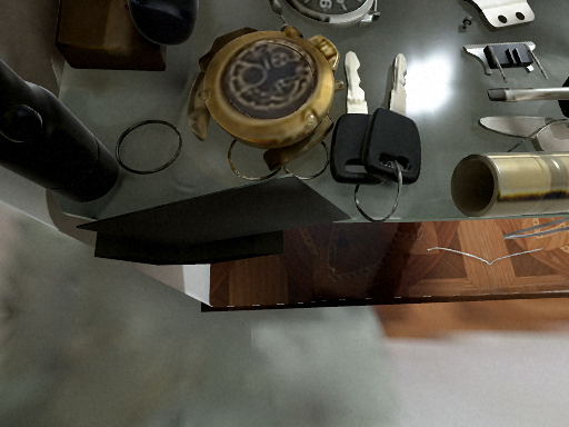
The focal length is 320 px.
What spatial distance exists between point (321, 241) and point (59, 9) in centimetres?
77.9

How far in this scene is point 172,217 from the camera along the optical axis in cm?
10.1

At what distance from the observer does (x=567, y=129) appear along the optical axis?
14.0 centimetres

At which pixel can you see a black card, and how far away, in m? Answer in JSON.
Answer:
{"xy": [279, 200], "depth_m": 0.090}

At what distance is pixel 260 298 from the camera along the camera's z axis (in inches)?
31.22

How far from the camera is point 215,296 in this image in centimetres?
78.0

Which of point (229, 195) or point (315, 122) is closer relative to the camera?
point (229, 195)

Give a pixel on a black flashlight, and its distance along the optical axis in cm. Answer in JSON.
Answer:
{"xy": [46, 144], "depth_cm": 7.9}

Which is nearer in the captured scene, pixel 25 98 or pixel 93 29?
pixel 25 98

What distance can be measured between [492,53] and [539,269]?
1.042 metres

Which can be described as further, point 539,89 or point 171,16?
point 539,89

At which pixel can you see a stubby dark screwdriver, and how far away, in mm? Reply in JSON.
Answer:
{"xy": [529, 95], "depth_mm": 136}

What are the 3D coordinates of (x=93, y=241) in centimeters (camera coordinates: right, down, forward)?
(-9.1, 1.3, 15.2)

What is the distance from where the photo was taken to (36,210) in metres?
0.108

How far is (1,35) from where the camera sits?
0.095 metres

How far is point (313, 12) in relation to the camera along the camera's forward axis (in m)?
0.138

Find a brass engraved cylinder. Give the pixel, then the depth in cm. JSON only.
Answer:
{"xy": [516, 171], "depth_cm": 10.2}

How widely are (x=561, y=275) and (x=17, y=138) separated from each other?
123.9cm

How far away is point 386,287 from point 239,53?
82.3cm

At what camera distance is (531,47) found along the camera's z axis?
0.504 ft

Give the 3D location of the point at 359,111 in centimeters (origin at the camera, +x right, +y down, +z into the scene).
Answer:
(3.1, -4.2, 13.3)
